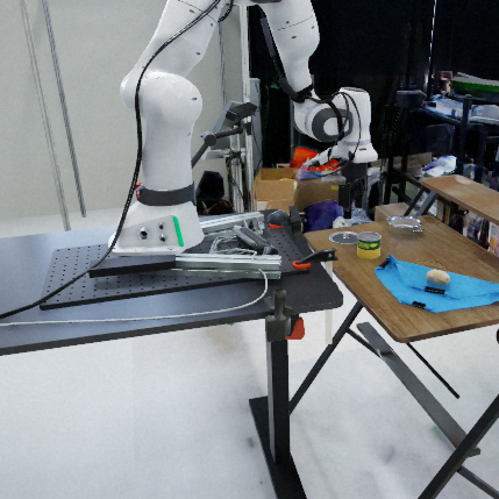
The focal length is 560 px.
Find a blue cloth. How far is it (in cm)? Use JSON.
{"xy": [406, 283], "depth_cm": 137.0}
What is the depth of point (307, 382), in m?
1.95
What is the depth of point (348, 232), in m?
1.70
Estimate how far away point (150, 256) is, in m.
1.26
